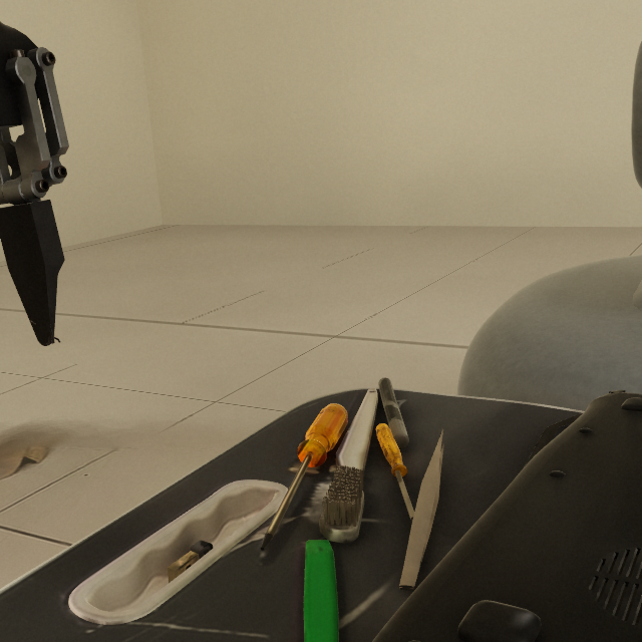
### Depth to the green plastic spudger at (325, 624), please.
The green plastic spudger at (325, 624) sits 26.3 cm from the camera.

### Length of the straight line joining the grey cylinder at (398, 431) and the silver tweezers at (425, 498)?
The distance separating the grey cylinder at (398, 431) and the silver tweezers at (425, 498) is roughly 7.2 cm.

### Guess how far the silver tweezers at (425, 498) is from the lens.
In this image, the depth of the silver tweezers at (425, 498) is roughly 33.3 cm.

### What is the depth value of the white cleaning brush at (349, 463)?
Measured from the camera, the white cleaning brush at (349, 463) is 37.6 cm away.

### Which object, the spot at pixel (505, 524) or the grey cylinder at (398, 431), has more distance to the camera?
Between the grey cylinder at (398, 431) and the spot at pixel (505, 524), the one that lies farther from the camera is the grey cylinder at (398, 431).

